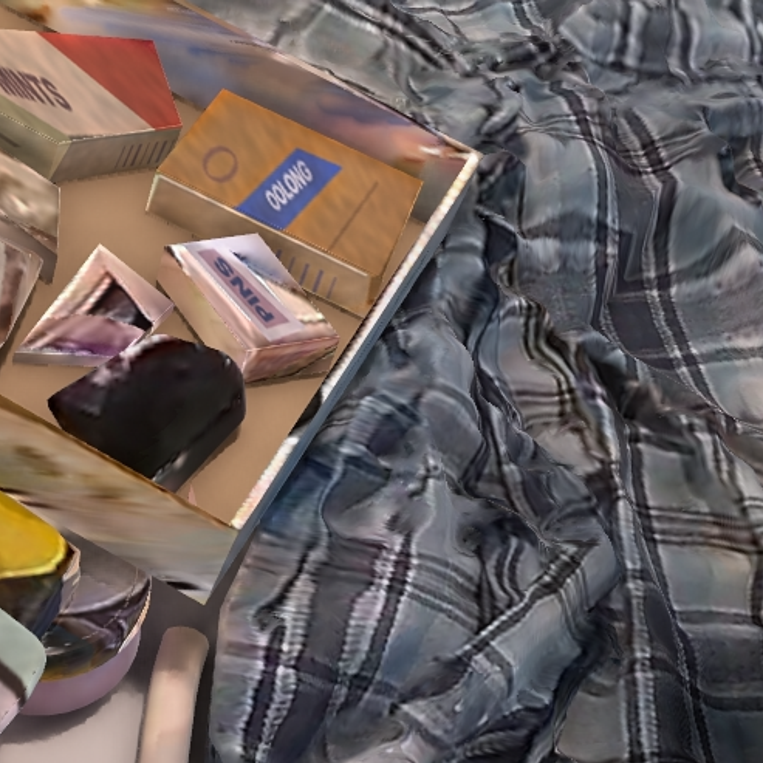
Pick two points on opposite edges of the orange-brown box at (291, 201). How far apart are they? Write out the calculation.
True size ≈ 8.1 cm
Edge pixels: (175, 147), (394, 250)
Apparent size = √((394 - 175)² + (250 - 147)²) = 242 px
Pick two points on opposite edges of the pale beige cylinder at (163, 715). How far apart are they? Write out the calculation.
True size ≈ 1.5 cm
Edge pixels: (145, 712), (193, 720)
Apparent size = √((193 - 145)² + (720 - 712)²) = 49 px
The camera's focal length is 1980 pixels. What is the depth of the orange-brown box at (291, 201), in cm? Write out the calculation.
Depth = focal length · true size / apparent size = 1980 · 8.1 / 242 = 66.3 cm
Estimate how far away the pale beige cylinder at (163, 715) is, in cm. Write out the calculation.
Depth = focal length · true size / apparent size = 1980 · 1.5 / 49 = 60.6 cm
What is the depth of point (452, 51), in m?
0.74
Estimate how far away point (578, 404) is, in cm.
69.0
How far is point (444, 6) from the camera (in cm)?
78.7
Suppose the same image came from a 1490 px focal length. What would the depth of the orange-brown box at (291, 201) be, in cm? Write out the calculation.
Depth = focal length · true size / apparent size = 1490 · 8.1 / 242 = 49.9 cm
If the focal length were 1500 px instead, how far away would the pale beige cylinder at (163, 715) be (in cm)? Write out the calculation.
Depth = focal length · true size / apparent size = 1500 · 1.5 / 49 = 45.9 cm
